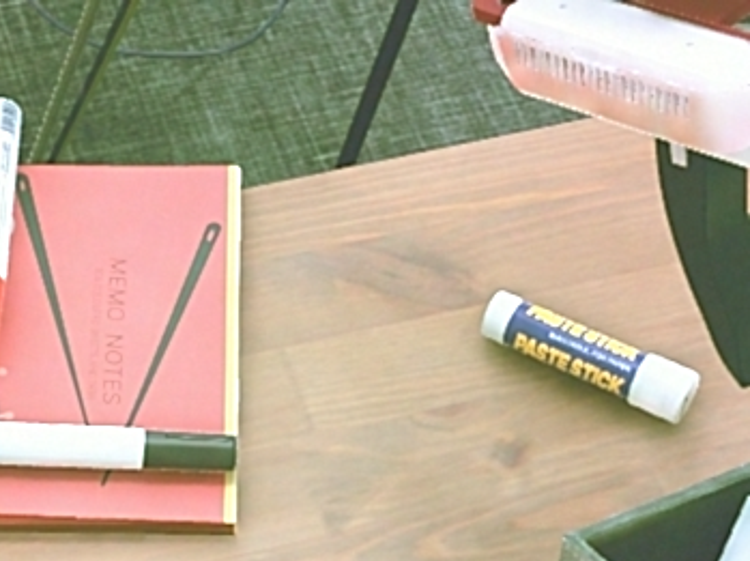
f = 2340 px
wondering how long the glue stick located at [579, 353] is
(in centimetres)
=> Around 6.3 centimetres
Please work out how wide the glue stick located at [579, 353] is. (in centimetres)
=> Around 1.8 centimetres
What is the distance between the camera and the marker located at [125, 443] (centimetres)?
=> Around 85.8 centimetres
Depth to the glue stick located at [579, 353], please. (in centimetres)
=> Around 89.3 centimetres
